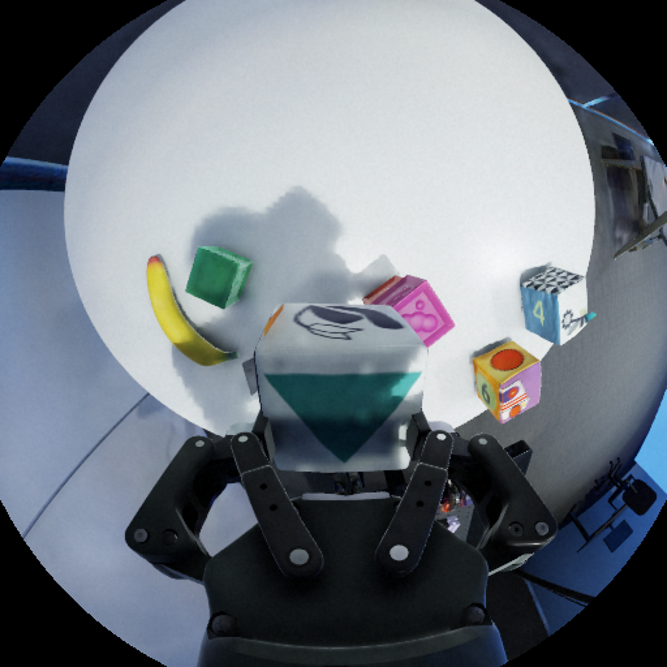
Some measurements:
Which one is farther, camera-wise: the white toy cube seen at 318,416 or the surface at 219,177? the surface at 219,177
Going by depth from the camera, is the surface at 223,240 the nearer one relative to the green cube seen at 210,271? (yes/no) no
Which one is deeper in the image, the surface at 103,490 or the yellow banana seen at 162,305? the surface at 103,490
